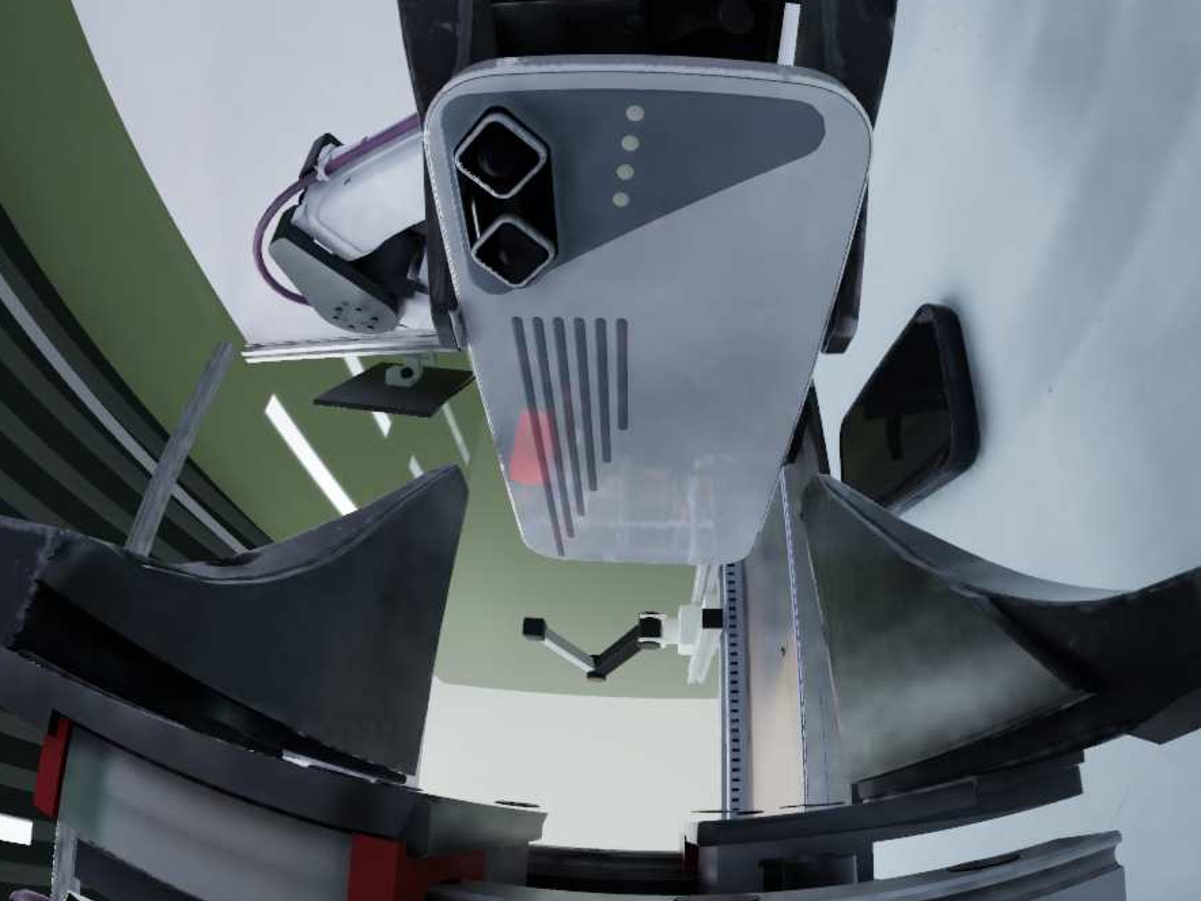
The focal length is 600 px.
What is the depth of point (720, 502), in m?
0.16
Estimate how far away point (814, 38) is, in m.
0.11
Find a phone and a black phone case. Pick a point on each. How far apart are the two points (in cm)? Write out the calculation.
Phone: pixel (609, 283), depth ≈ 10.4 cm
Black phone case: pixel (968, 430), depth ≈ 20.6 cm
Gap in the image plane ≈ 13.1 cm
Depth gap = 20.6 - 10.4 = 10.2 cm
Distance = √(gap in the image plane² + depth gap²) = √(13.1² + 10.2²) = 16.6 cm
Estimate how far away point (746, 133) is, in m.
0.08
